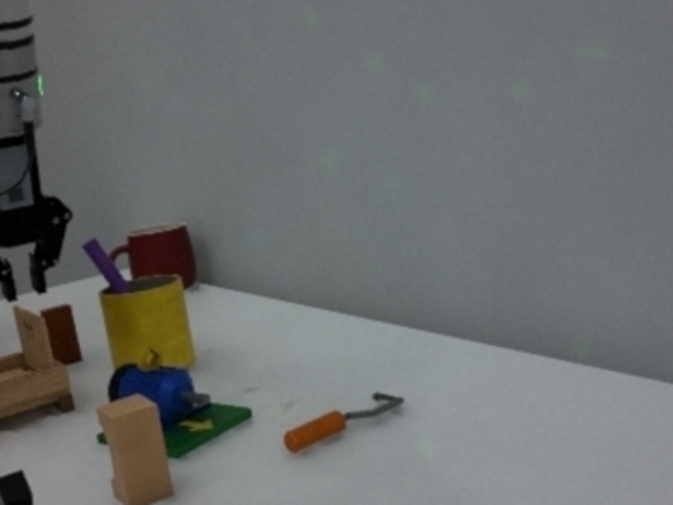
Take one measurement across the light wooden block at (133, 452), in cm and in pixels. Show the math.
Actual span ~ 3.2 cm
Opposite edges: (111, 457), (164, 446)
Span in the image = sqrt((164 - 111)**2 + (457 - 446)**2) = 54 px
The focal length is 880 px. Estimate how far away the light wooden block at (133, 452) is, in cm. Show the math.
Depth = focal length * actual span / span in the image = 880 * 3.2 / 54 = 52.1 cm
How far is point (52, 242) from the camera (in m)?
0.752
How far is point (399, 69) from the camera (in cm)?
75.5
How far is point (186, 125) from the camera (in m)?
1.147
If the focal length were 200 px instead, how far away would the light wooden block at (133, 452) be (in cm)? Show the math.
Depth = focal length * actual span / span in the image = 200 * 3.2 / 54 = 11.9 cm
